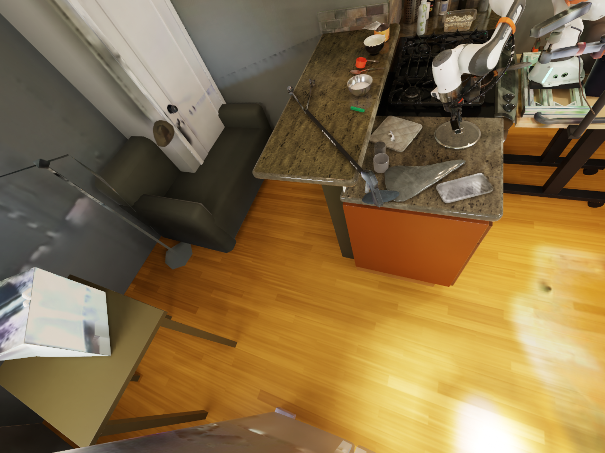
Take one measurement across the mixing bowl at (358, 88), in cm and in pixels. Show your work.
Real span ≈ 12.6 cm
Edge pixels: (351, 92), (369, 75)
Span in pixels = √((369 - 351)² + (92 - 75)²) = 25 px
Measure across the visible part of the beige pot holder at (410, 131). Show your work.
Real span ≈ 20.0 cm
Edge pixels: (378, 126), (413, 139)
Span in pixels = √((413 - 378)² + (139 - 126)²) = 37 px
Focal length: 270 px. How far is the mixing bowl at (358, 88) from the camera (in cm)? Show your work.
Distance from the camera = focal length × real span / span in pixels = 270 × 12.6 / 25 = 136.1 cm
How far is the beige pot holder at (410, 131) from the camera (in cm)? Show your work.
Distance from the camera = focal length × real span / span in pixels = 270 × 20.0 / 37 = 145.9 cm
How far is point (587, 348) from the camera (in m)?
1.454
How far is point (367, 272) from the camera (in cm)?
197.4
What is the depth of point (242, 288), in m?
2.162
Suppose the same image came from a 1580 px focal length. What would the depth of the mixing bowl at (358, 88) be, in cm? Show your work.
Distance from the camera = focal length × real span / span in pixels = 1580 × 12.6 / 25 = 796.3 cm
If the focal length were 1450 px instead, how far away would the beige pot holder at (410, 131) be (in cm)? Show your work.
Distance from the camera = focal length × real span / span in pixels = 1450 × 20.0 / 37 = 783.8 cm
